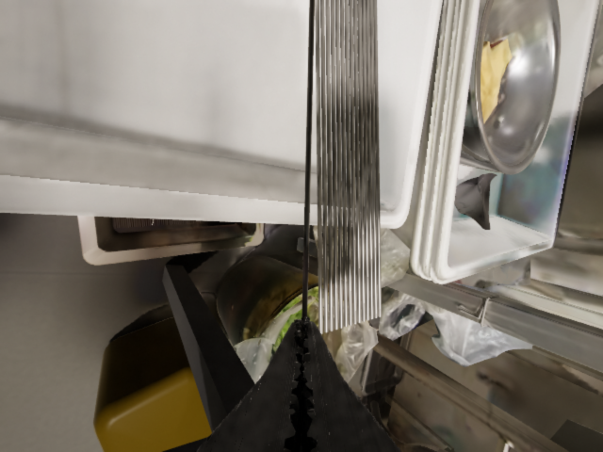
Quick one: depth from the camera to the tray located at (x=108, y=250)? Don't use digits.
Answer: four hundred sixty-nine millimetres
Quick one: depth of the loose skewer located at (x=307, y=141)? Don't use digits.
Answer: ninety-two millimetres
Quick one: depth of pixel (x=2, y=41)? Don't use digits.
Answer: one hundred ten millimetres
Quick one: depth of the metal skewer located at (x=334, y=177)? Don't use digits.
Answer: one hundred forty-six millimetres
